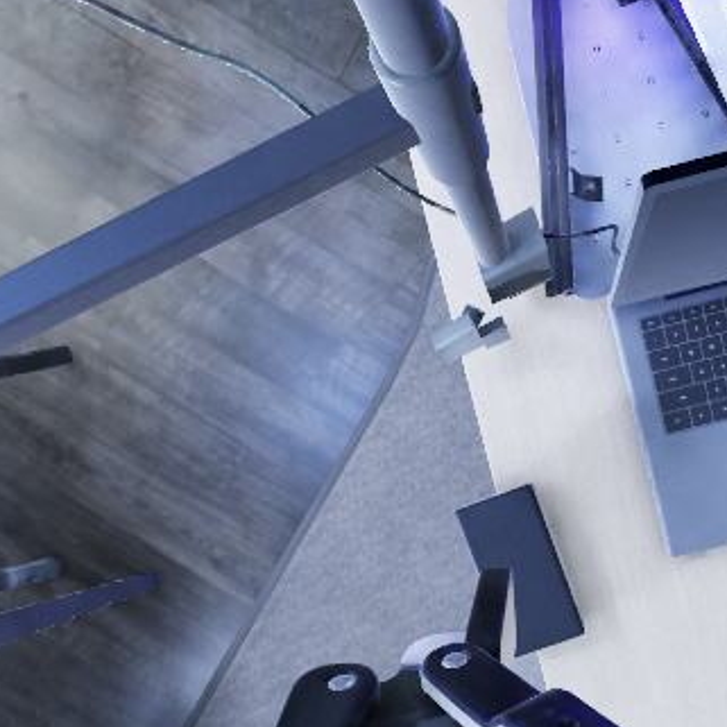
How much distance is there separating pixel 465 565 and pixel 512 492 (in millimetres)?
831

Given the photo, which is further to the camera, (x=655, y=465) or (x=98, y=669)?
(x=98, y=669)

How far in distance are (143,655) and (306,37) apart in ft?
4.489

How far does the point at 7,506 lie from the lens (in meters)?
1.648

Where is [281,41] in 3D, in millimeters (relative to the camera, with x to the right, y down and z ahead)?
(-126, -634, 1565)

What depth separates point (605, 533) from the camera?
55.8 centimetres

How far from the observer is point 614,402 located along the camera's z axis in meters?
0.571

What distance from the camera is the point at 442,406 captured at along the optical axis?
1366mm

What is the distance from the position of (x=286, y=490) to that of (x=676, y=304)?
1061 mm

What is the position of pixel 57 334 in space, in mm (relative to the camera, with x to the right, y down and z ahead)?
(-619, -31, 1652)

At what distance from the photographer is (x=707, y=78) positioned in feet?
1.842

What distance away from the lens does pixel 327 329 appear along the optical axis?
1467mm

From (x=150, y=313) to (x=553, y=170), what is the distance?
117.1cm

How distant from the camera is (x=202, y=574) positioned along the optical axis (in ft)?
4.896

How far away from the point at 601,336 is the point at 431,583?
0.899 metres

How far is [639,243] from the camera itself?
0.389m

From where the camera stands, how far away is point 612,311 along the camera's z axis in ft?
1.850

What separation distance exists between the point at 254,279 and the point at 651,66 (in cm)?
105.3

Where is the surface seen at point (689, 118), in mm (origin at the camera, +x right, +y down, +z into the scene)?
(295, -215, 570)
